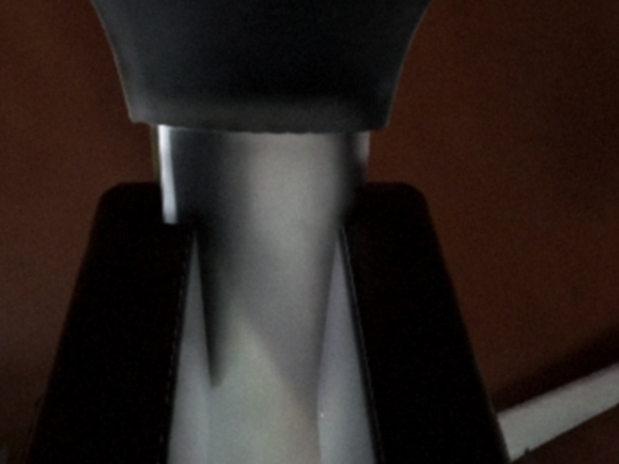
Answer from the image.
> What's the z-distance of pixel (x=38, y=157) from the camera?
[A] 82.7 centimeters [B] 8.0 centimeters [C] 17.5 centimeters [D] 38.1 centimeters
[C]
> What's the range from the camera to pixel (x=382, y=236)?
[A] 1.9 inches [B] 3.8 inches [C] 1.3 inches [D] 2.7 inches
[D]
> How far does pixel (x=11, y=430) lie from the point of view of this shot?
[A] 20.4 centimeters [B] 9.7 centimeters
[A]
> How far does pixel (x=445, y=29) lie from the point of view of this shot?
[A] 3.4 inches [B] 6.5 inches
[B]
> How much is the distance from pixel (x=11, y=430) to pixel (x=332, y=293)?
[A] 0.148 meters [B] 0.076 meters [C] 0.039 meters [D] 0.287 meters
[A]
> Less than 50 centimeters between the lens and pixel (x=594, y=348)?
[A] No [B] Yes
[B]
